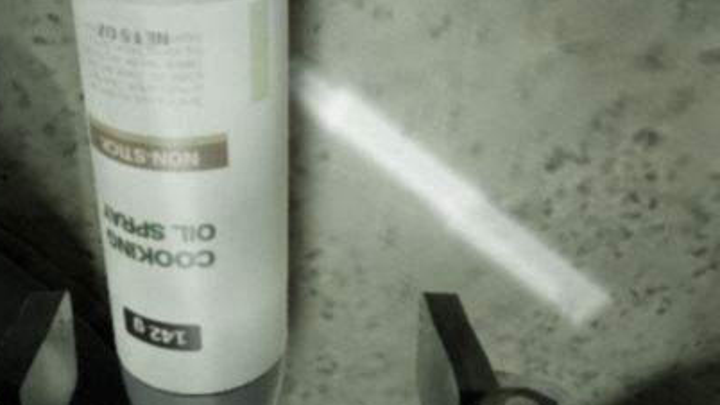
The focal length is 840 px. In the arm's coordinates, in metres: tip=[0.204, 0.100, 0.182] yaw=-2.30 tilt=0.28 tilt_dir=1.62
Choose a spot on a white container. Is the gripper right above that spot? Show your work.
White container: at (201, 223)
Spot straight below the gripper: (308, 136)
Error right in the image: about -0.018 m
Error up in the image: about 0.000 m
Image right, in the arm's axes = (cos(yaw), sin(yaw)) = (cos(-2.30), sin(-2.30)) = (-0.666, -0.746)
Image up, in the arm's axes = (-sin(yaw), cos(yaw)) = (0.746, -0.666)
Move = error right * image right + error up * image up = -0.018 * (-0.666, -0.746) + 0.000 * (0.746, -0.666) = (0.012, 0.013) m
New position = tip + move = (0.204, 0.100) + (0.012, 0.013) = (0.216, 0.113) m
Length of the move = sqrt(0.012^2 + 0.013^2) = 0.018 m
Lined up (within 0.02 m)? 0.018 < 0.02, so yes
